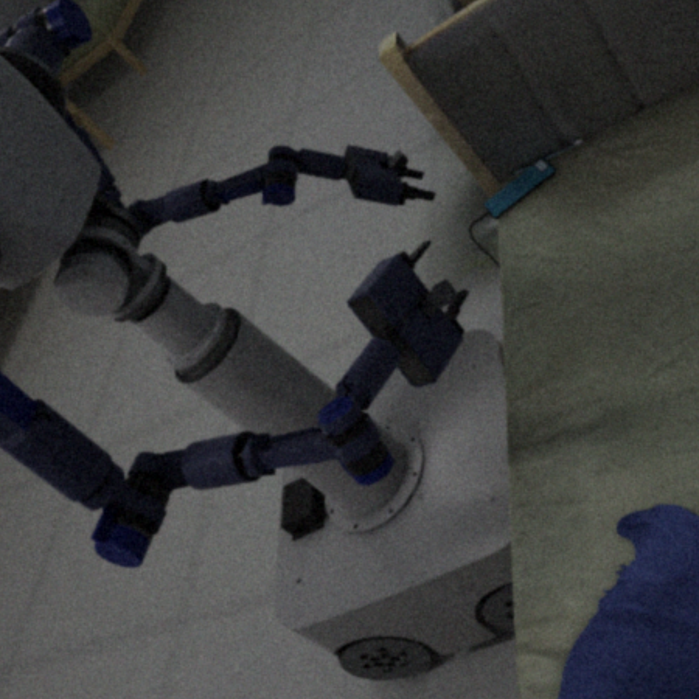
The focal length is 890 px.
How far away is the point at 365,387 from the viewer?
1.038 metres

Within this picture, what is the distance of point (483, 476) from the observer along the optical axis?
1.666 m

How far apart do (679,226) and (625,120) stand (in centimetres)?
35.7

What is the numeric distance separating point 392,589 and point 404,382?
0.483 m

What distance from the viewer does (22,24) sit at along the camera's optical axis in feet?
5.032

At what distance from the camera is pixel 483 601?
1.687 metres

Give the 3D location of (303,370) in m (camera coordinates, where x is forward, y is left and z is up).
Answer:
(1.640, 0.084, -0.038)

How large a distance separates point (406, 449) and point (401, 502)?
12.1 centimetres

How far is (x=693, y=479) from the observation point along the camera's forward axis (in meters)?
1.188

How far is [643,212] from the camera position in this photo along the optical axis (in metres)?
1.531

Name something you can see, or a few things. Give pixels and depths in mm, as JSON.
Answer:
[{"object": "smartphone", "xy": [499, 202], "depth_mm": 1798}]

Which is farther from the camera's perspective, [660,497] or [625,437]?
[625,437]

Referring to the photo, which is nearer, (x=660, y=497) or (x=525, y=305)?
(x=660, y=497)

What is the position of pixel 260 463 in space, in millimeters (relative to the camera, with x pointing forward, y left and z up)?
(1111, 111, -142)

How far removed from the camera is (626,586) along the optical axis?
45.50 inches

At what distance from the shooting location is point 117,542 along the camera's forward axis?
3.749 ft

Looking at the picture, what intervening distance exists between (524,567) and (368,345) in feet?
1.433

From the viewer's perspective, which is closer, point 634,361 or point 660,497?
point 660,497
